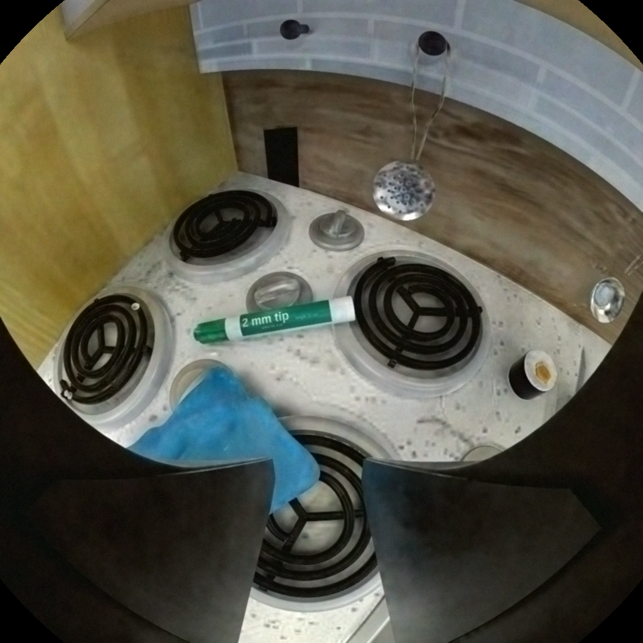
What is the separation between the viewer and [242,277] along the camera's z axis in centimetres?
23.8

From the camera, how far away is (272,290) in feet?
0.681

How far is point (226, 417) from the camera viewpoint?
16.8 cm

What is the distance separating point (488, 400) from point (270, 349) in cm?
16.9

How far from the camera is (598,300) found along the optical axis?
0.508ft

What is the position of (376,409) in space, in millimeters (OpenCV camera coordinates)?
(37, 59, 182)

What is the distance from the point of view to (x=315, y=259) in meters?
0.249

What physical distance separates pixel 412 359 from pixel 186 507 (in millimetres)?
168

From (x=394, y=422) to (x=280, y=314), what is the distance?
105 millimetres

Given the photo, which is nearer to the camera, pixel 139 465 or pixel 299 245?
pixel 139 465

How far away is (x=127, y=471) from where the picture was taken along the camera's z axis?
0.074 feet

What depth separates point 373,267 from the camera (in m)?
0.220

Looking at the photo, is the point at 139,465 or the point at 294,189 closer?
the point at 139,465

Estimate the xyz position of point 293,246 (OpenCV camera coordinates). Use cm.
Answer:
(-2.6, -7.0, 25.8)

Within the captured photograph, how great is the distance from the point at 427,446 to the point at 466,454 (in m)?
0.029

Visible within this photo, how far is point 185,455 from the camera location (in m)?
0.157

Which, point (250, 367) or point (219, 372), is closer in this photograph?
point (219, 372)
